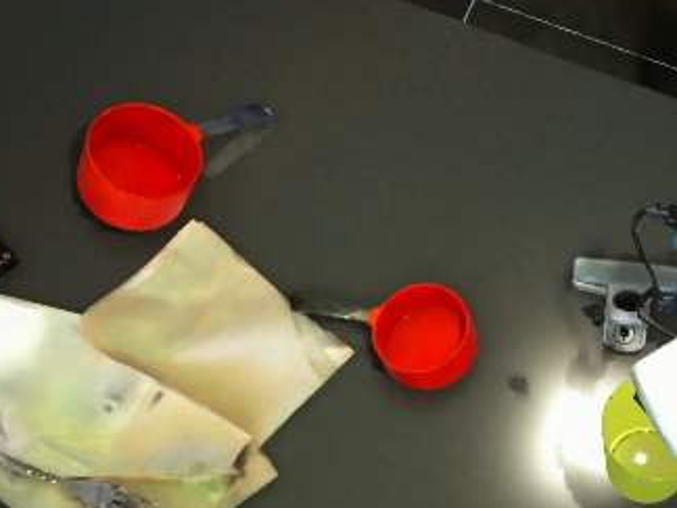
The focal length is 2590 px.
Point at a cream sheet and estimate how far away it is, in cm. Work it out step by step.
Position in the image: (209, 364)
Endpoints: (10, 297), (246, 498)
Size in pixels = √((246 − 10)² + (498 − 297)²) = 310 px
Physical size ≈ 23.9 cm
Distance from the camera = focal length × physical size / size in pixels = 2590 × 23.9 / 310 = 199.7 cm
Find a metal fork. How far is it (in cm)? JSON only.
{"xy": [90, 492], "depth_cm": 186.7}
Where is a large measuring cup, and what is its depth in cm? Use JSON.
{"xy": [130, 147], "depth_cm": 198.2}
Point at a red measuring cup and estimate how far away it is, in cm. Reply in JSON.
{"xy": [421, 314], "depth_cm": 193.7}
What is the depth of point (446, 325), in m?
1.93
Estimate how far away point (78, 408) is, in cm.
189.2
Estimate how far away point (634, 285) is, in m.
1.93
